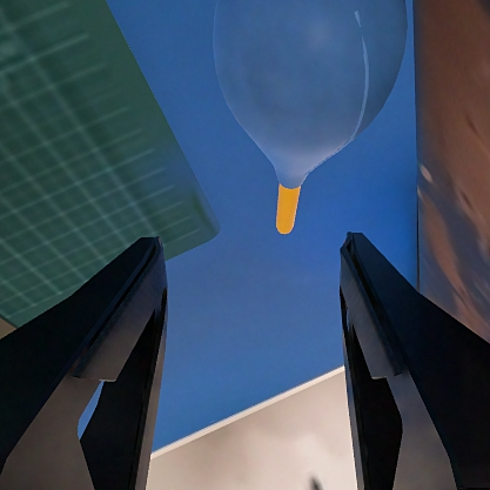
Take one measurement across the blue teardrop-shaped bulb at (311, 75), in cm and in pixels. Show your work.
True span ≈ 4.5 cm
Opposite edges: (216, 4), (372, 120)
Span in pixels = √((372 − 216)² + (120 − 4)²) = 194 px
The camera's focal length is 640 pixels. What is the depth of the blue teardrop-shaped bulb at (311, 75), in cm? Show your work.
Distance from the camera = focal length × true span ÷ span in pixels = 640 × 4.5 ÷ 194 = 14.8 cm
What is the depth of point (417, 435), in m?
0.081
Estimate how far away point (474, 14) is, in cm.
15.2
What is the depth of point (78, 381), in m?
0.089
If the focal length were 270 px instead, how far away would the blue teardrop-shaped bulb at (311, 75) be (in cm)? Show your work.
Distance from the camera = focal length × true span ÷ span in pixels = 270 × 4.5 ÷ 194 = 6.3 cm
